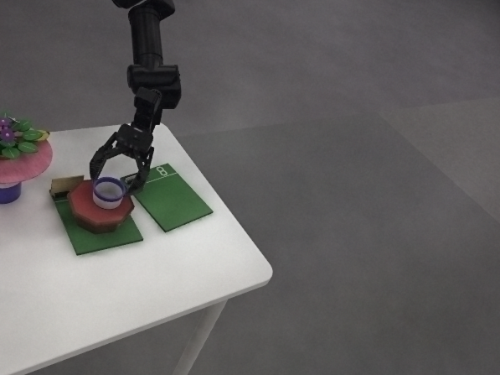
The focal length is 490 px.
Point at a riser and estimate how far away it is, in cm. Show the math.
Pixel: (95, 215)
Opposite edges: (67, 196), (124, 220)
Size in pixels = √((124 − 67)² + (220 − 196)²) = 62 px
True size ≈ 13.5 cm
Depth = focal length × true size ÷ size in pixels = 490 × 13.5 ÷ 62 = 106.7 cm
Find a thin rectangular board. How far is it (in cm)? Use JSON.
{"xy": [62, 184], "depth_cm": 109.4}
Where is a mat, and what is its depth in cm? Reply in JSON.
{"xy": [95, 242], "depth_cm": 104.2}
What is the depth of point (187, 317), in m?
1.925
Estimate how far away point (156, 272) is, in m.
1.042
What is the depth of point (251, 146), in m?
2.903
